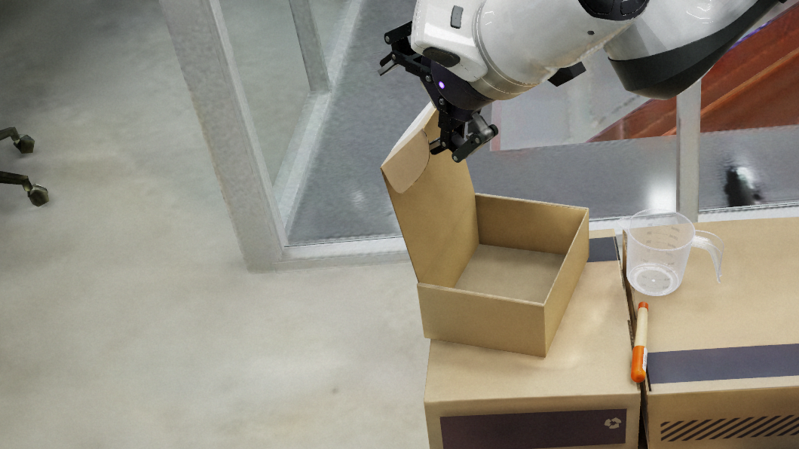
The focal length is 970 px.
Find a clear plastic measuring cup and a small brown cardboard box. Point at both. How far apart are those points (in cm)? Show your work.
Clear plastic measuring cup: at (658, 245), depth ~ 122.9 cm
Small brown cardboard box: at (525, 262), depth ~ 127.8 cm
Offset across the image ~ 16.9 cm
Depth offset = 127.8 - 122.9 = 4.9 cm
Straight-line distance = sqrt(offset across the image**2 + depth offset**2) = sqrt(16.9**2 + 4.9**2) = 17.6 cm
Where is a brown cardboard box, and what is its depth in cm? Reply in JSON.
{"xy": [463, 398], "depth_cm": 109.1}
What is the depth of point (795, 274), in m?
1.208
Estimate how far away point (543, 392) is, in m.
1.085
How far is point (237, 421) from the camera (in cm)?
215.1
